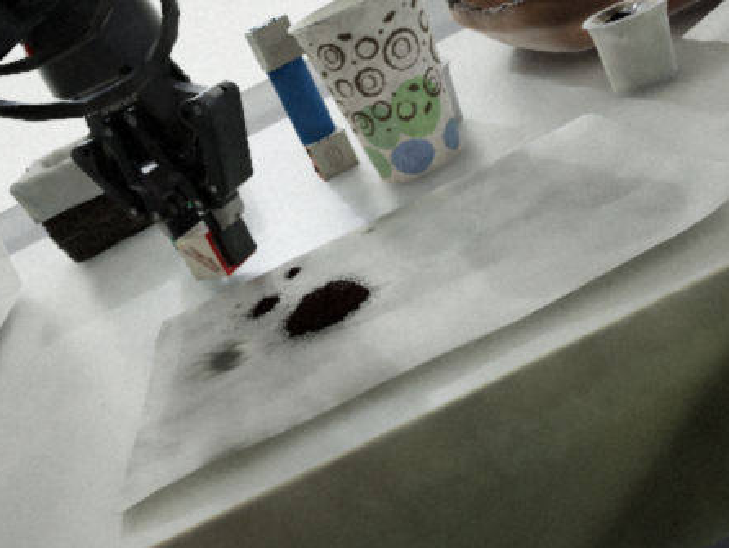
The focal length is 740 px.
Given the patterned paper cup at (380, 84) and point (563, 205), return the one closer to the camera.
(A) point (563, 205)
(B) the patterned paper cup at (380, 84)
A
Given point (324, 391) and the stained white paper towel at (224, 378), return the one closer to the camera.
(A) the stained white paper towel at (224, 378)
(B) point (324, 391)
B
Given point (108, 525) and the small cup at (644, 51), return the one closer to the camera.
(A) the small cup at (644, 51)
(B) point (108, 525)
B
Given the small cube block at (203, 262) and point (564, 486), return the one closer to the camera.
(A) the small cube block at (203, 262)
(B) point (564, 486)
B
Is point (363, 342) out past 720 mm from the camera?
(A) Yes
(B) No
B
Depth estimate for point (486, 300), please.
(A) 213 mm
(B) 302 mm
B
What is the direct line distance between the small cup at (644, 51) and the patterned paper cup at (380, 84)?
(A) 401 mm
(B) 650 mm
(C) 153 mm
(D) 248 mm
C
